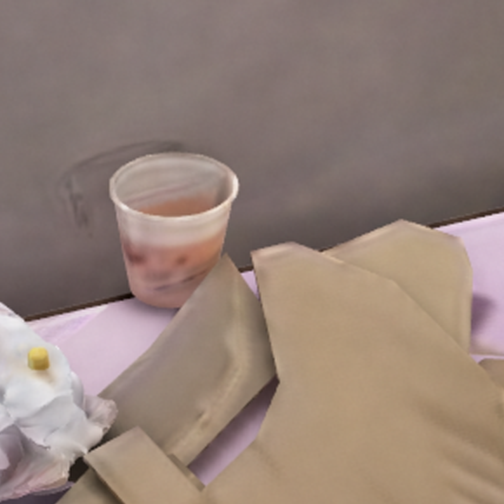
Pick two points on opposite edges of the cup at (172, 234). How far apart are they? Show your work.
Physical size ~ 8.9 cm
Edges: (172, 153), (172, 307)
Size in pixels = 307 - 153 = 154 px
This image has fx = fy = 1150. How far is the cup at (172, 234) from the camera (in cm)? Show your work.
Distance = focal length * physical size / size in pixels = 1150 * 8.9 / 154 = 66.5 cm
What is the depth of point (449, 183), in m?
0.804
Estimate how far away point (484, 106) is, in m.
0.784
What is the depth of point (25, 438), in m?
0.504
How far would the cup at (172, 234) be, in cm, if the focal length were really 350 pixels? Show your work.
Distance = focal length * physical size / size in pixels = 350 * 8.9 / 154 = 20.2 cm
